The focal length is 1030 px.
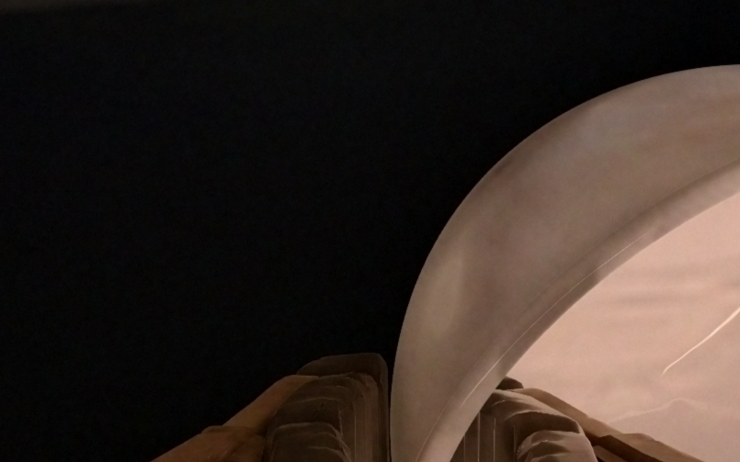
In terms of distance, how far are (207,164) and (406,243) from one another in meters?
0.113

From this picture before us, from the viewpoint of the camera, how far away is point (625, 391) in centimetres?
22.2

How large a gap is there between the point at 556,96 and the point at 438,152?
63 mm

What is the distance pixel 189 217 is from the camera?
0.473 meters

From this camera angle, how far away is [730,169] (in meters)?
0.117

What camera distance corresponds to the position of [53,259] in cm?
46.5

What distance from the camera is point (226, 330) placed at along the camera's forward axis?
1.689 ft

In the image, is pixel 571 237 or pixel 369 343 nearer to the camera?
pixel 571 237

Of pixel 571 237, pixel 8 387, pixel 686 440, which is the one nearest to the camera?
pixel 571 237

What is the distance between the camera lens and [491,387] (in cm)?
12.5

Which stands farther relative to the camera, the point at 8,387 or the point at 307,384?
the point at 8,387

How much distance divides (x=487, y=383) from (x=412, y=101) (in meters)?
0.356

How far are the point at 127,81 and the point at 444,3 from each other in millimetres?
141

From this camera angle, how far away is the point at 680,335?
218 millimetres

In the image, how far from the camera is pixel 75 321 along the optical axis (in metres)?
0.487

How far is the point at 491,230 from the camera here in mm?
146

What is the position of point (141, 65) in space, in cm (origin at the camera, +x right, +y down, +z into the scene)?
(-9.5, -6.9, 42.6)

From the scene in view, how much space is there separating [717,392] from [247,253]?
0.305 m

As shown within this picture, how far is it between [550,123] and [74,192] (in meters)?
0.326

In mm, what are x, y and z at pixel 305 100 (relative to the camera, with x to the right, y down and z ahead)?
(-29, -58, 456)

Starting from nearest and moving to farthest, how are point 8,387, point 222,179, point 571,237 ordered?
1. point 571,237
2. point 222,179
3. point 8,387

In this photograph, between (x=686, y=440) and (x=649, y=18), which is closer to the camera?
(x=686, y=440)

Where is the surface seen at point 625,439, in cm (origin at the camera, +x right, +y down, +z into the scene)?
(3.1, 2.5, 12.4)
